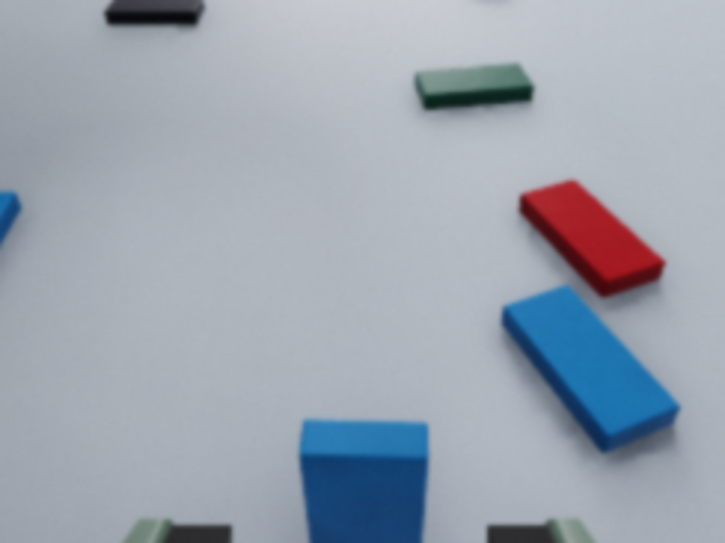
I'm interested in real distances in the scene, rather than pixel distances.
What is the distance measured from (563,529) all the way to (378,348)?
0.332 feet

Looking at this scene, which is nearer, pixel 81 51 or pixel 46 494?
pixel 46 494

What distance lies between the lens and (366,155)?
0.254 metres

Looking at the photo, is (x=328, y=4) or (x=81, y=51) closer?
(x=81, y=51)

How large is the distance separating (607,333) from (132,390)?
120 mm

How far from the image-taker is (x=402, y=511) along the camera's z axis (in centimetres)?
12.4

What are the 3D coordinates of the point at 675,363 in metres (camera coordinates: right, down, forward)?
(0.080, 0.023, 0.183)

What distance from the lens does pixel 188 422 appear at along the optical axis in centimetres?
17.3

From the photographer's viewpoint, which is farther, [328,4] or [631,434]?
[328,4]

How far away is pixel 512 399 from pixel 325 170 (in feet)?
0.360

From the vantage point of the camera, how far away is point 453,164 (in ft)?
0.819

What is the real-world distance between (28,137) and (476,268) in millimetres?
176

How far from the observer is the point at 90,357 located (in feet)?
0.616

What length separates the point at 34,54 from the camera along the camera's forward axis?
1.044ft

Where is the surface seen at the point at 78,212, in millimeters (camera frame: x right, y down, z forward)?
(-92, -20, 233)

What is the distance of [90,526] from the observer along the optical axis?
0.505 feet

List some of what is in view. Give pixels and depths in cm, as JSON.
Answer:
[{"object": "red domino", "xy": [583, 247], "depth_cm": 20.5}, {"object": "green domino", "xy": [512, 87], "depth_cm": 27.5}, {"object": "black domino", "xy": [123, 7], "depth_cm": 33.9}, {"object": "blue domino", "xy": [595, 354], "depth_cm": 17.6}]

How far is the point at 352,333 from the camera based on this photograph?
192 millimetres
